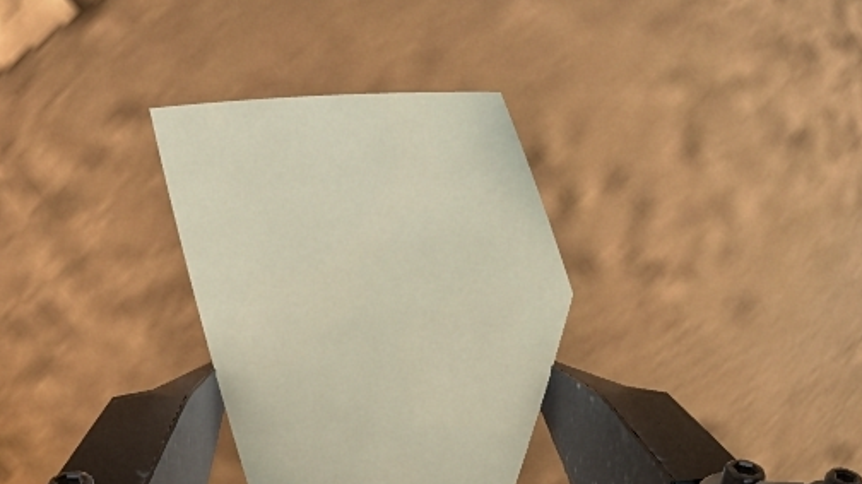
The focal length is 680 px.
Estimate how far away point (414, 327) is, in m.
0.120
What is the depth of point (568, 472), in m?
0.109
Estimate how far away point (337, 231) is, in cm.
11.7
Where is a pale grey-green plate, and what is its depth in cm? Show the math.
Location: (387, 368)
Edge pixels: (220, 394), (569, 307)
Apparent size = √((569 - 220)² + (394 - 307)²) = 360 px
True size ≈ 6.5 cm
Depth = focal length · true size / apparent size = 680 · 6.5 / 360 = 12.3 cm
